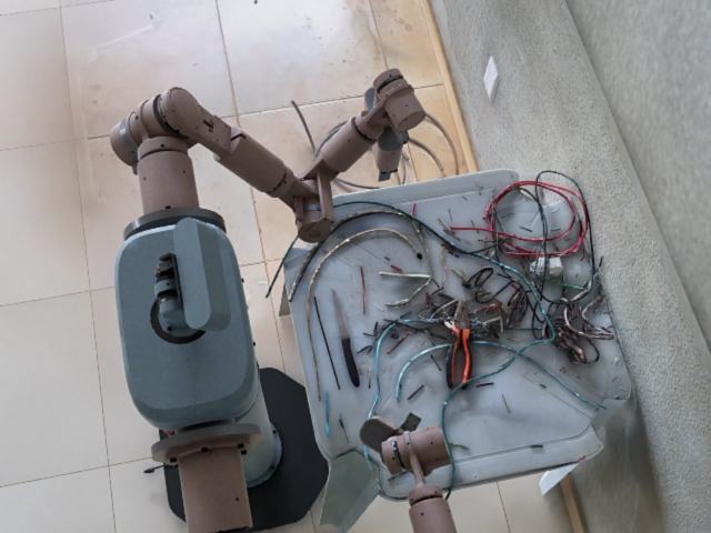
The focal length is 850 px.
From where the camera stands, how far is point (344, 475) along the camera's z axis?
1.92m

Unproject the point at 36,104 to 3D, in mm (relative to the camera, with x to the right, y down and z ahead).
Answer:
(-1054, -533, 2793)

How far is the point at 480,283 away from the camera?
1.87 m

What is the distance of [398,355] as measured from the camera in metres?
1.82

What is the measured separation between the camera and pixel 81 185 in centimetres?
269.3

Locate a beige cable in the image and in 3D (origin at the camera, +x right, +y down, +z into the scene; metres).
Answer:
[419,254], at (0.143, -0.026, 1.895)

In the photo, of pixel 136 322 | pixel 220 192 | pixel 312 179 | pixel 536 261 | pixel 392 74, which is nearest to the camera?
pixel 136 322

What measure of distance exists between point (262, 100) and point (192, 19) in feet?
1.35

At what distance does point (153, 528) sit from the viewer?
232.6cm

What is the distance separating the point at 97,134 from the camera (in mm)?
2763

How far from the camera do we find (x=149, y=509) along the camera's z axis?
7.688 ft

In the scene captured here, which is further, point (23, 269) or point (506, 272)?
point (23, 269)

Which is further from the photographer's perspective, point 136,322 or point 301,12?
point 301,12

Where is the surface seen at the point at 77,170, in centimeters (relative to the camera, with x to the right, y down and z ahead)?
(-89.2, -30.8, 271.3)

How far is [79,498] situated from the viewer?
234.6cm

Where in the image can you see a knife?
(348, 352)

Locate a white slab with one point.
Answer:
(490, 74)

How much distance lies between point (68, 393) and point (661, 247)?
1696 mm

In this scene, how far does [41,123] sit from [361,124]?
1592 millimetres

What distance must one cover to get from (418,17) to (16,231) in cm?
153.4
